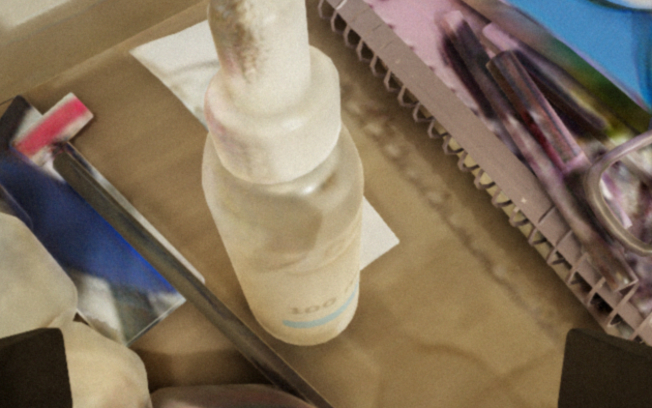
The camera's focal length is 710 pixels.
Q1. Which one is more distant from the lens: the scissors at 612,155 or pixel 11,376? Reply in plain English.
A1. The scissors at 612,155 is more distant.

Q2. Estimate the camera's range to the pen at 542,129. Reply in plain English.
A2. Somewhere near 0.240 m.

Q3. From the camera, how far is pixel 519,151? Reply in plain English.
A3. I'd say 0.252 m.

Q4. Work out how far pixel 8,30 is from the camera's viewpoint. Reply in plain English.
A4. About 0.568 m from the camera.

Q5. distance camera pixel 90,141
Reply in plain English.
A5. Estimated at 0.279 m.

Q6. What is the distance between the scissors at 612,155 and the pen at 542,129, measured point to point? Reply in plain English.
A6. 0.024 m

